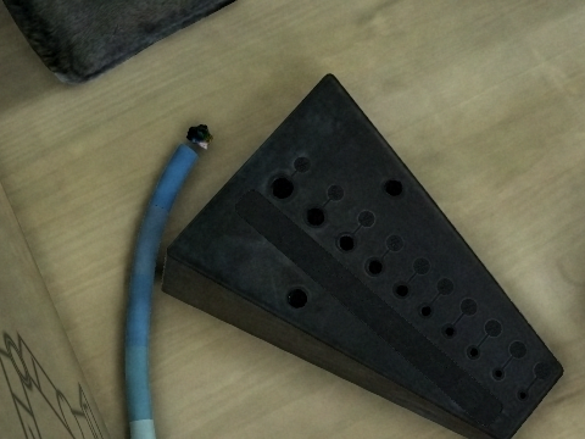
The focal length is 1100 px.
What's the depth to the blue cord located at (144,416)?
It's roughly 578 mm from the lens.

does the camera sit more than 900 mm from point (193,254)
No

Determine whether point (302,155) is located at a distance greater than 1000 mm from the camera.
No

